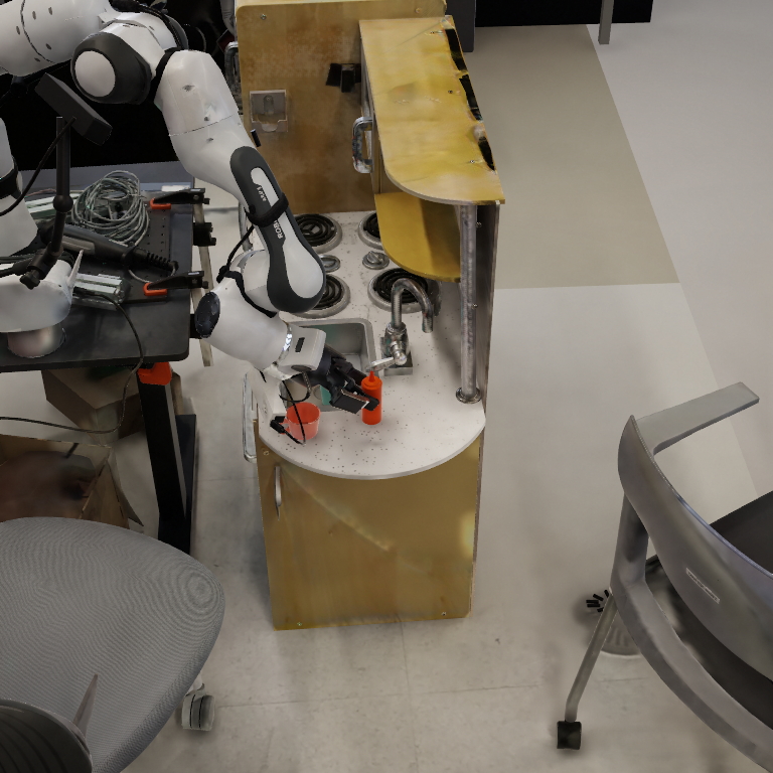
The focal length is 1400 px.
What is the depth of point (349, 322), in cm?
257.6
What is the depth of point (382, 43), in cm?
251.3
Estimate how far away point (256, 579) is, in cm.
284.5
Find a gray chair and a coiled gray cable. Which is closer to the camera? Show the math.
Gray chair: pixel (729, 647), depth: about 202.8 cm
Coiled gray cable: pixel (105, 179), depth: about 254.3 cm
Depths: 202.8 < 254.3
Closer: gray chair
